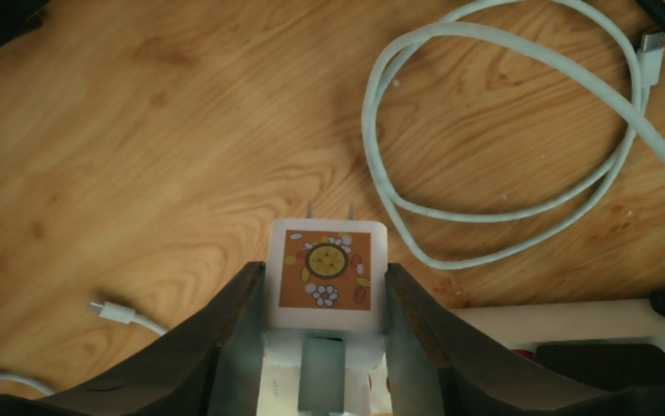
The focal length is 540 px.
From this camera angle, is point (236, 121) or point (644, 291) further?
point (644, 291)

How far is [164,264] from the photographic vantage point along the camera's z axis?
27.7cm

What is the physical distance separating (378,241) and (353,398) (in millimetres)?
125

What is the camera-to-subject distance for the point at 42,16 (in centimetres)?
21.8

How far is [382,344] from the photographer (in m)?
0.14

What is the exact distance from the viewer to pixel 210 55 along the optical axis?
0.23 m

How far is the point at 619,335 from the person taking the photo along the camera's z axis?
10.45 inches

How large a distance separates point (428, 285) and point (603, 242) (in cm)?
9.0

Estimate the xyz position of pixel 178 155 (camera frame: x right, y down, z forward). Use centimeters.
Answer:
(-7.1, -2.4, 24.8)

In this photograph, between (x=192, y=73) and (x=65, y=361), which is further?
(x=65, y=361)

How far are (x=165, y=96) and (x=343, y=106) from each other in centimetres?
7.7

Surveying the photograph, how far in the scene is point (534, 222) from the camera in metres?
0.27

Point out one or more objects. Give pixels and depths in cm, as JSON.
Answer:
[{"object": "white square plug", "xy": [338, 260], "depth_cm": 13.9}]

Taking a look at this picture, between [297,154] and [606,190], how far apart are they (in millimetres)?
145

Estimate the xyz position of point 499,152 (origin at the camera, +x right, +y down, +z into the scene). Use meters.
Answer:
(0.077, -0.026, 0.248)

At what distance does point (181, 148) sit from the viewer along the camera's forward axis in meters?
0.25

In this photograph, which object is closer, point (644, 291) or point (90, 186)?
point (90, 186)

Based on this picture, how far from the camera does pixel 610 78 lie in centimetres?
23.2
